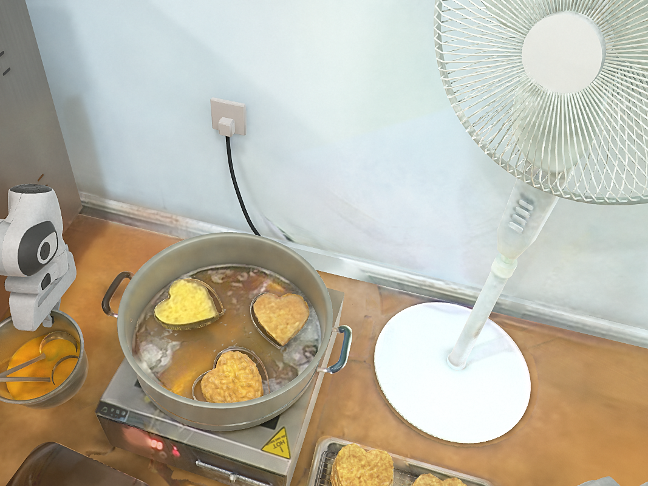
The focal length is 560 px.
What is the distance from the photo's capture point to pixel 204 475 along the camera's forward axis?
1180mm

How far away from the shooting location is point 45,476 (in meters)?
0.996

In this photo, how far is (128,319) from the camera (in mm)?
1131

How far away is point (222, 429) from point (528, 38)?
33.39 inches

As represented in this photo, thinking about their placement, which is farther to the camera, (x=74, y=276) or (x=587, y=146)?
(x=74, y=276)

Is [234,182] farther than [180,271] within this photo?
Yes

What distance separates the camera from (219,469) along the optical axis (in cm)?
111.0

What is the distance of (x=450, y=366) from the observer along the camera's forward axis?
55.63 inches

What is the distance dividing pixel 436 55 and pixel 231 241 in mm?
640

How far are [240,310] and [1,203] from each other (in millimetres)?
557

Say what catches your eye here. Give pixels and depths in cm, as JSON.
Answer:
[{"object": "steel ladle", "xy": [65, 335], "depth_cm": 116.2}, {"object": "white pedestal fan", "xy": [481, 371], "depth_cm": 141.8}, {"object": "yellow heart cake", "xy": [185, 304], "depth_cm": 122.0}, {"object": "fried heart cake", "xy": [285, 311], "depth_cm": 123.8}]

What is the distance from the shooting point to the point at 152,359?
1.140m

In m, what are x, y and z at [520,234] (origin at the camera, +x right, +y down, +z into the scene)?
(0.351, -0.016, 1.019)

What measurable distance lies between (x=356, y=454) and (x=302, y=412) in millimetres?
158

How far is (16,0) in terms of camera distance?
3.518 feet

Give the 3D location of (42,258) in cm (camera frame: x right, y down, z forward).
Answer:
(-48.2, 2.7, 94.7)

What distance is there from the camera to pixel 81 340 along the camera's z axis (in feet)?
3.535

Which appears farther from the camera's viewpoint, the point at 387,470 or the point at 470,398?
the point at 470,398
